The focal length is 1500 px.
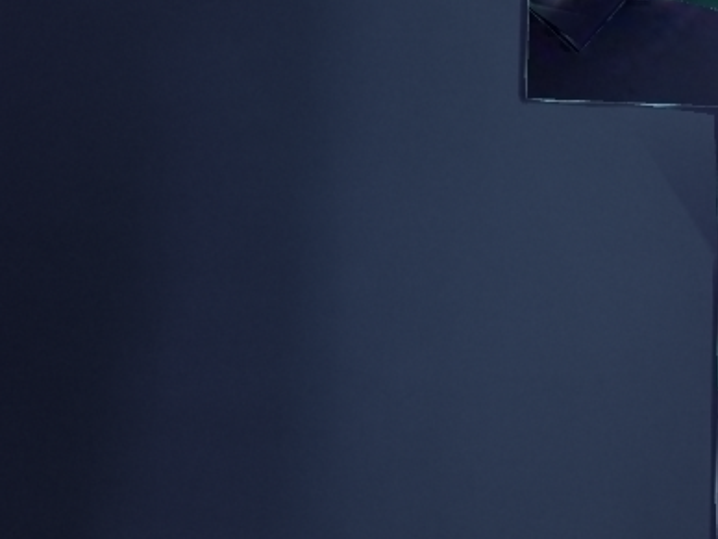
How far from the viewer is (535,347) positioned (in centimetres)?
11.6

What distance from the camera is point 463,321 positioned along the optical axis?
0.12m

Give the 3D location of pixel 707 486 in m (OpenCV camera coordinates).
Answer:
(0.027, 0.017, 0.115)

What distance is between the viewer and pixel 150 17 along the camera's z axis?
0.12 m

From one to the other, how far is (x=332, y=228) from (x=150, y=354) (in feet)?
0.06

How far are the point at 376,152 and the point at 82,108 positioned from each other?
2.3 centimetres

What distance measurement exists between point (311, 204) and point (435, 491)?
2.4cm

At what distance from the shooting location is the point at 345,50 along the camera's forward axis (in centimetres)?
11.8

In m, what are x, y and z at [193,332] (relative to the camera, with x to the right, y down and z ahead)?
(-0.013, 0.005, 0.115)

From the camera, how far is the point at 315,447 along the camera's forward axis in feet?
0.37

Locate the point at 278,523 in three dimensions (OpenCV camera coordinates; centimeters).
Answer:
(-0.6, 1.9, 11.3)

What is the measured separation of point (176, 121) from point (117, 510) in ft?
0.10

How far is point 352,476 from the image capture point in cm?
11.4

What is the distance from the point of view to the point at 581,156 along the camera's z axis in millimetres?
117

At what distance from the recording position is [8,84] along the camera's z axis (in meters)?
0.12

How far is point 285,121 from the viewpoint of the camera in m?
0.12
